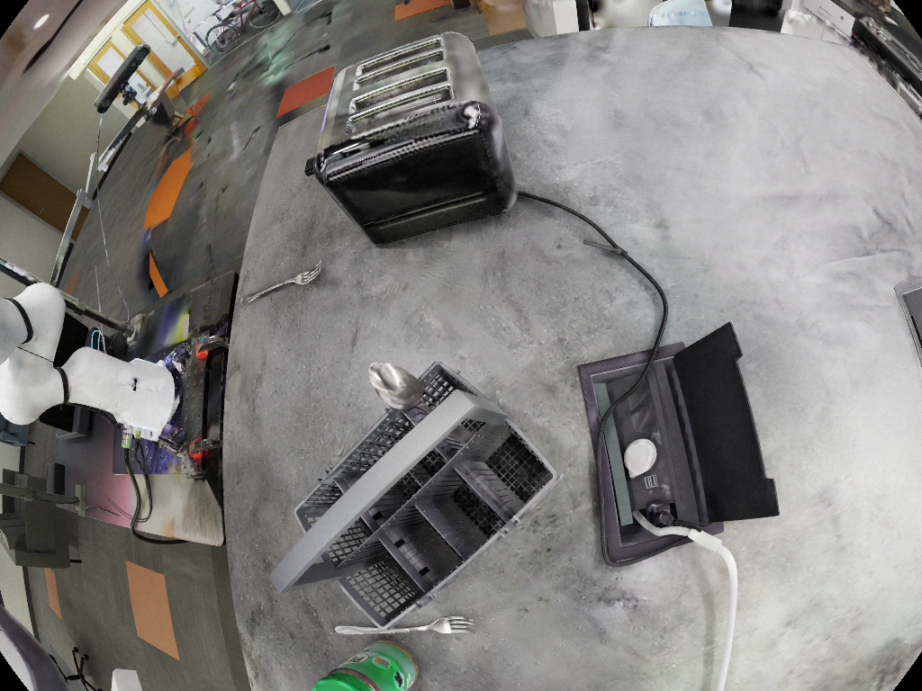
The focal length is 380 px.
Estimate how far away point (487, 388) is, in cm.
44.9
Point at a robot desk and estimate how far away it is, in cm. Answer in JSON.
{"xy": [193, 336], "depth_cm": 71.4}
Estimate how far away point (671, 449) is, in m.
0.37
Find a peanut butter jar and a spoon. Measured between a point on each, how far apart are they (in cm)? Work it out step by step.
Peanut butter jar: at (384, 656), depth ≈ 32.4 cm
Spoon: at (394, 390), depth ≈ 32.2 cm
Offset across the image ≈ 31.4 cm
Depth offset = 32.4 - 32.2 = 0.2 cm
Distance = √(offset across the image² + depth offset²) = √(31.4² + 0.2²) = 31.4 cm
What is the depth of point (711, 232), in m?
0.43
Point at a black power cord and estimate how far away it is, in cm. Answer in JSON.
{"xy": [621, 252], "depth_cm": 44.6}
